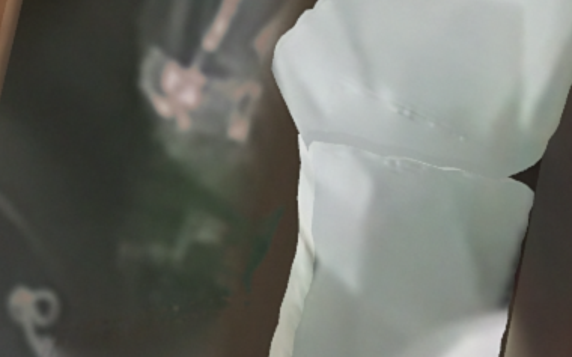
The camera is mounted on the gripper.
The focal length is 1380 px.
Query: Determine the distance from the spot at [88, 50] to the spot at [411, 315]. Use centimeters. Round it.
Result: 11 centimeters
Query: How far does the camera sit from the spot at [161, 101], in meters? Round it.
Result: 0.34 meters
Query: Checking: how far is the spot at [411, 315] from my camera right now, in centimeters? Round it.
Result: 29 centimeters
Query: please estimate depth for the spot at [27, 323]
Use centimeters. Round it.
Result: 33 centimeters
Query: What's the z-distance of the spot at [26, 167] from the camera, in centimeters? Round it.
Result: 33 centimeters
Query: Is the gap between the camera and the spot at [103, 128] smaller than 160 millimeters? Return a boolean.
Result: False
